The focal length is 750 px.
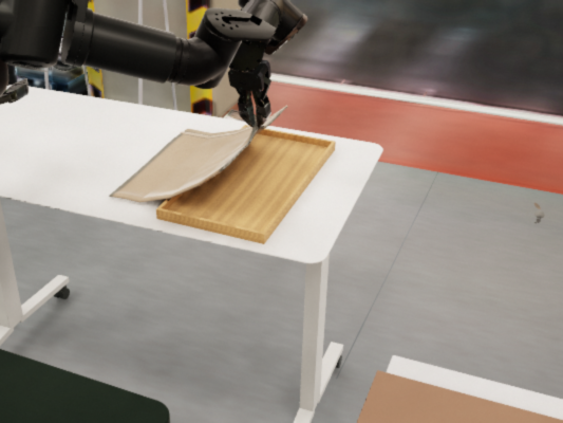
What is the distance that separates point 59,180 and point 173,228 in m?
0.37

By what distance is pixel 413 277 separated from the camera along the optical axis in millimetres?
2867

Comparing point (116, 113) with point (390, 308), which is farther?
point (390, 308)

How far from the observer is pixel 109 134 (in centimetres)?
204.3

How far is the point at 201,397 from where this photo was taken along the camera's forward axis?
2.30m

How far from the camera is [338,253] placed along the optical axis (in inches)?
118.13

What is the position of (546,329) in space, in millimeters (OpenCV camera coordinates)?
(915, 407, 2616)

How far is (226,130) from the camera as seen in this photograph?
2.08 m

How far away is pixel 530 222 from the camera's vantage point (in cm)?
323.6

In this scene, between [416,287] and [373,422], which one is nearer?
[373,422]

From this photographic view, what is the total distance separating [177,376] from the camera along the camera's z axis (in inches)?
93.32

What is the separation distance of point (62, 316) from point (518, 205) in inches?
78.73

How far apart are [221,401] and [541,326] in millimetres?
1153

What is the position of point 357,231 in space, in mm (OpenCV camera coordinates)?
(317, 82, 3149)

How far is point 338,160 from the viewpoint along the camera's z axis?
194.1cm

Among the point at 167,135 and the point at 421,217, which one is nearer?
the point at 167,135

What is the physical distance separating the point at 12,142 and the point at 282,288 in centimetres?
117.3

